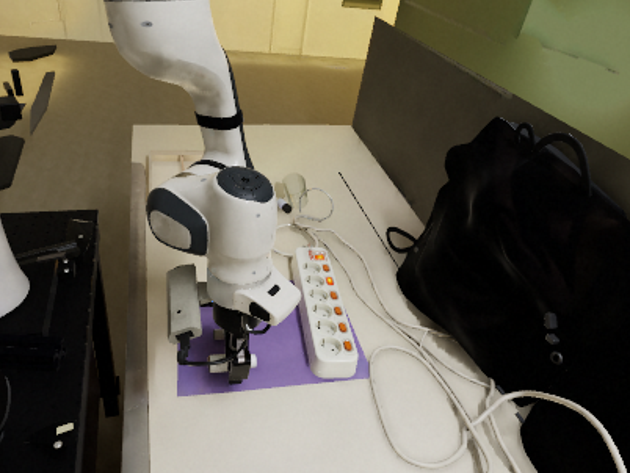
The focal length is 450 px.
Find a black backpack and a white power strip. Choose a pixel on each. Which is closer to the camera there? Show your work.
Black backpack: at (563, 268), depth ≈ 63.9 cm
White power strip: at (336, 337), depth ≈ 78.4 cm
Depths: 63.9 < 78.4
Answer: black backpack
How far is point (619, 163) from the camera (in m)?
0.661
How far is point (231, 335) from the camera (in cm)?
66.3
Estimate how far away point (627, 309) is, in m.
0.626
